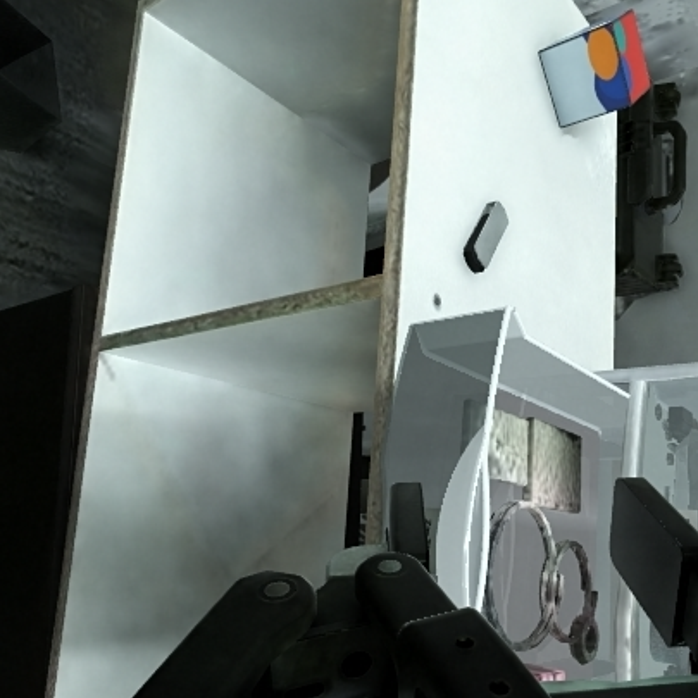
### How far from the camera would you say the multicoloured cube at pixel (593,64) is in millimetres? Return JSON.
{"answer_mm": 512}

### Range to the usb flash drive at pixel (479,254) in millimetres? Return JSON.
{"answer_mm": 426}

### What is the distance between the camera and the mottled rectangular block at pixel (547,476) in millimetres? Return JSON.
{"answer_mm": 333}

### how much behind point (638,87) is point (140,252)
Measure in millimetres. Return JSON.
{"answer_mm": 94}

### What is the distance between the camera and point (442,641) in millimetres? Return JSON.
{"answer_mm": 88}

